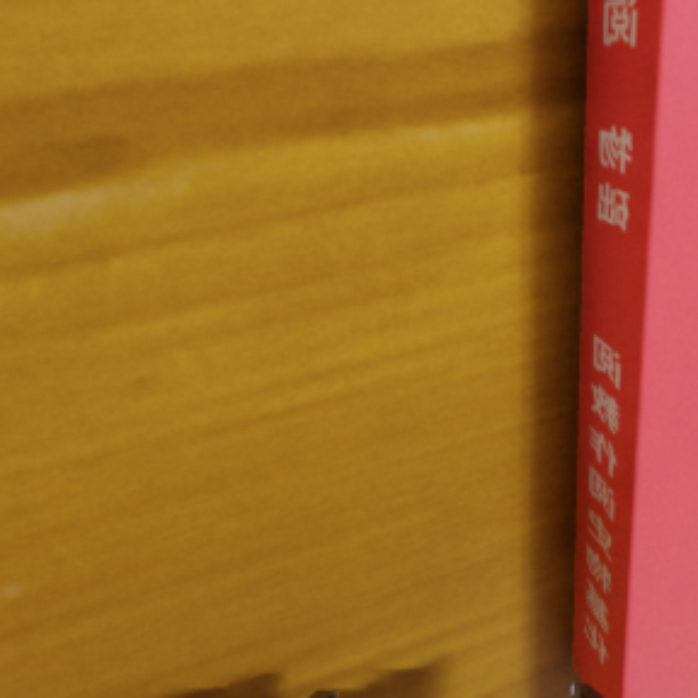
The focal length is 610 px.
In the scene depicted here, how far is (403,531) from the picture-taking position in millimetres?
161

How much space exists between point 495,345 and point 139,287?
0.247ft

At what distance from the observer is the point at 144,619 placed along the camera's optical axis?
6.22 inches

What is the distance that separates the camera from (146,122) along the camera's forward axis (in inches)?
4.19

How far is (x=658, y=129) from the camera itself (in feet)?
0.310

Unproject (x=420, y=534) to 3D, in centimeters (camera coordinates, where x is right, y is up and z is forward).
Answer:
(2.0, -4.2, 16.3)

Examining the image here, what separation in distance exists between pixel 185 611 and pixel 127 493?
1.36 inches

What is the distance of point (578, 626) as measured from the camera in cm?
18.5

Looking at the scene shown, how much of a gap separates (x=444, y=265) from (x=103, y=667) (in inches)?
4.50

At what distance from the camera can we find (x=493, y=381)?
145 millimetres

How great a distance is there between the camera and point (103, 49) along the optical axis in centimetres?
10.0

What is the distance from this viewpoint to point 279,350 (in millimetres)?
132

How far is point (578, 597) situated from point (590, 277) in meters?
0.097

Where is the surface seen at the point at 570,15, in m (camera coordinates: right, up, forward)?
(0.045, 0.067, 0.106)

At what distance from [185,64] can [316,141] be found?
0.026 meters

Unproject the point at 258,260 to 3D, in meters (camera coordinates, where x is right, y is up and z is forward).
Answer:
(-0.016, 0.019, 0.122)

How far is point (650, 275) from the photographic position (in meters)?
0.108
